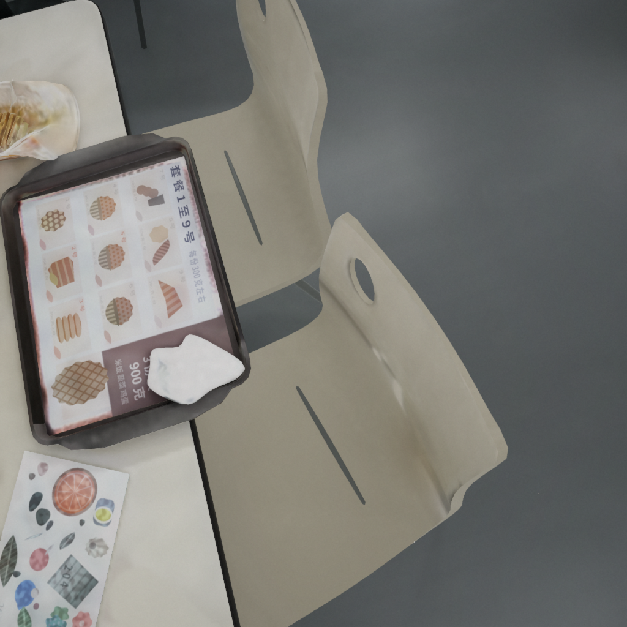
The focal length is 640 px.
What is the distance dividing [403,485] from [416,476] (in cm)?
3.2

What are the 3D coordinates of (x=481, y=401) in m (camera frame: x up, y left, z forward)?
(-0.095, -0.180, 0.680)

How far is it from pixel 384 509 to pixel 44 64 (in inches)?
36.33

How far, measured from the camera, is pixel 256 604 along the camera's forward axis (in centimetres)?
101.7

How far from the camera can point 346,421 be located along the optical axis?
1.13 m

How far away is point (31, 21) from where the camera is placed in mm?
1072

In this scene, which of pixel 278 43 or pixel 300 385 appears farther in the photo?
pixel 300 385

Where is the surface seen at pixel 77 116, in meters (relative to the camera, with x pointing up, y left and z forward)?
(0.307, 0.368, 0.993)

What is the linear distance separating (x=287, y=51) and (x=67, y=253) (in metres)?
0.45

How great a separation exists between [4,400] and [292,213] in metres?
0.64

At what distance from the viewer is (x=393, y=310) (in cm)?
79.0

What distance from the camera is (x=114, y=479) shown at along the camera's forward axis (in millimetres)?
796

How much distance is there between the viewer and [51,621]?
747 mm

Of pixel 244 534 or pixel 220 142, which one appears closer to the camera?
pixel 244 534

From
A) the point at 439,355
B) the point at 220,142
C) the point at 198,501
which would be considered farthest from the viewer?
the point at 220,142

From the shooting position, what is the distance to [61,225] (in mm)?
925

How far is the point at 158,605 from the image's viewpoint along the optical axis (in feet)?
2.44
